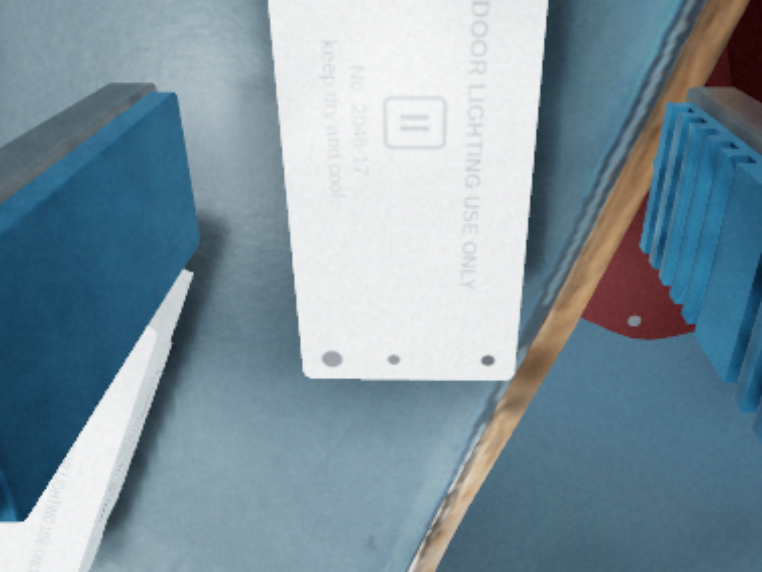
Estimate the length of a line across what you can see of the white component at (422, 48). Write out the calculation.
True size ≈ 3.7 cm
Endpoints: (272, 48), (544, 48)
Apparent size = 544 − 272 = 272 px
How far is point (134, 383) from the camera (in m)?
0.118
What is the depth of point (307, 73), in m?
0.092
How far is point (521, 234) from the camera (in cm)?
10.3
